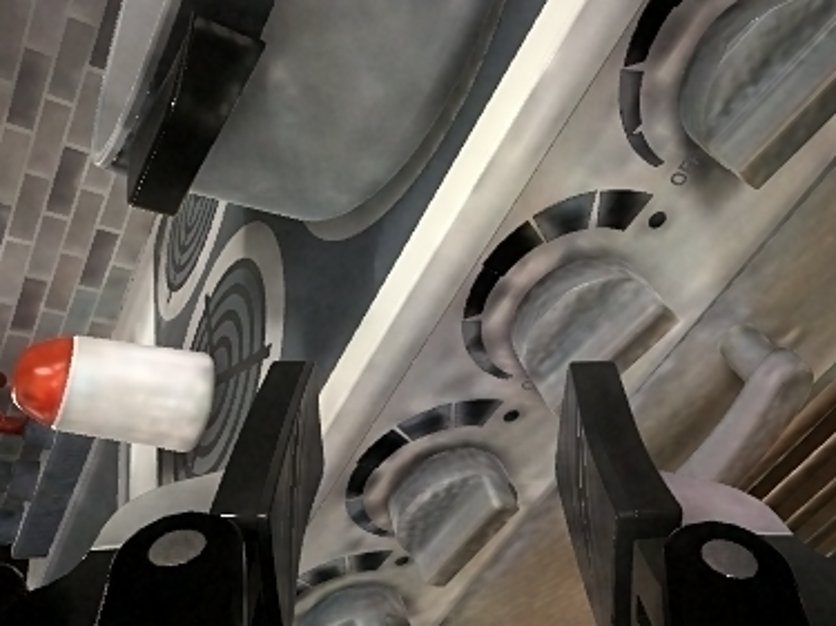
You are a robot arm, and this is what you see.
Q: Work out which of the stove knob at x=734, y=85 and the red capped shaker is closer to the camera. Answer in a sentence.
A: The stove knob is closer to the camera.
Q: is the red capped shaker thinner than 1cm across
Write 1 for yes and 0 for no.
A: 0
